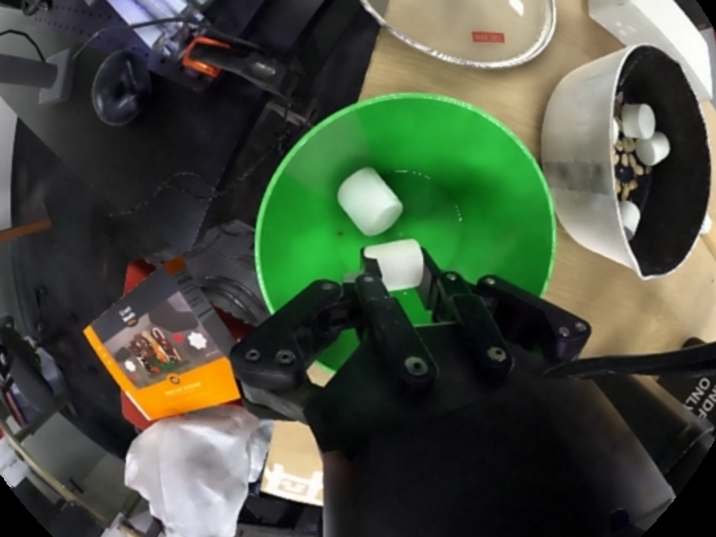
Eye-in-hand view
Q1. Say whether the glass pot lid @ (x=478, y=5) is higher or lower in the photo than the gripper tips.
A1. In the photo, the glass pot lid @ (x=478, y=5) appears higher than the gripper tips.

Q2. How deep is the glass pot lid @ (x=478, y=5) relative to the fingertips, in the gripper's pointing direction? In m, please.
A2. Looks like 0.025 m.

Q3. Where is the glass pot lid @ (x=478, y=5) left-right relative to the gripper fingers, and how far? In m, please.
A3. 0.063 m to the right or so.

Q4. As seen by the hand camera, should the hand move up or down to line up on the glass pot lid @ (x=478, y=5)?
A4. It's up.

